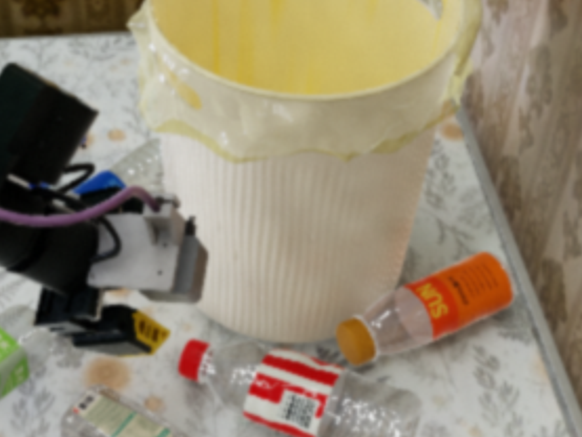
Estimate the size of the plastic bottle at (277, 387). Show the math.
Real span: about 18.6 cm
Opposite edges: (201, 362), (415, 435)
Apparent span = sqrt((415 - 201)^2 + (435 - 362)^2) = 226 px
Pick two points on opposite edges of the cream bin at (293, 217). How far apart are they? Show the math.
Real span: about 24.6 cm
Opposite edges: (138, 67), (426, 170)
Apparent span = sqrt((426 - 138)^2 + (170 - 67)^2) = 306 px
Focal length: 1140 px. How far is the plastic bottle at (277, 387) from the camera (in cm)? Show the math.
Depth = focal length * real span / apparent span = 1140 * 18.6 / 226 = 93.8 cm
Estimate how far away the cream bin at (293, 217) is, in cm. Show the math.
Depth = focal length * real span / apparent span = 1140 * 24.6 / 306 = 91.6 cm
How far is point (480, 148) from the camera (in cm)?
123.1
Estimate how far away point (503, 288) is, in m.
1.011
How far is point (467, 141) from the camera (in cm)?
123.6
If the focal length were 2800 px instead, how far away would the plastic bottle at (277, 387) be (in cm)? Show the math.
Depth = focal length * real span / apparent span = 2800 * 18.6 / 226 = 230.4 cm
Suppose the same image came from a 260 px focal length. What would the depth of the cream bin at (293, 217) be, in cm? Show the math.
Depth = focal length * real span / apparent span = 260 * 24.6 / 306 = 20.9 cm
